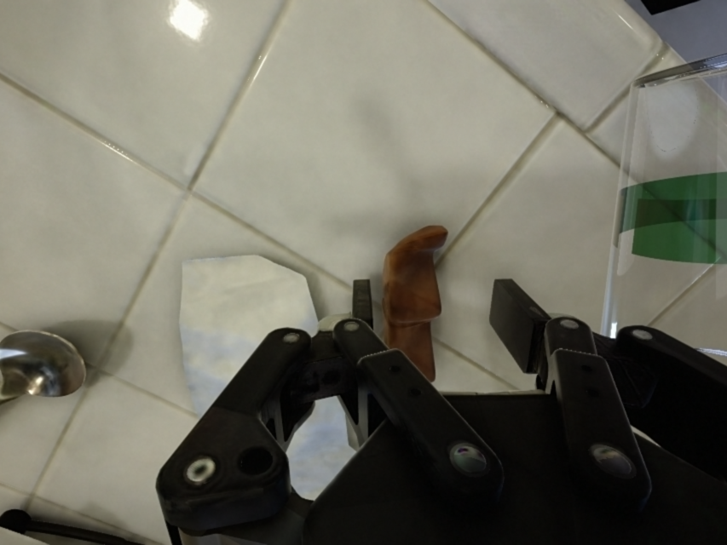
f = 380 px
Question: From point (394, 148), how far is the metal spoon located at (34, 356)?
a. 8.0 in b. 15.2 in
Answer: a.

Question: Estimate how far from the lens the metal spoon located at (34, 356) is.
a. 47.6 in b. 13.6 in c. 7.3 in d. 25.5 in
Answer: c.

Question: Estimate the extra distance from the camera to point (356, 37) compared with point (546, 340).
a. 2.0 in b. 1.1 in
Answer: b.

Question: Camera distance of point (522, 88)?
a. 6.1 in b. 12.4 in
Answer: a.

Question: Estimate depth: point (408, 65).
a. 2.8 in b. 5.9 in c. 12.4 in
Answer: b.

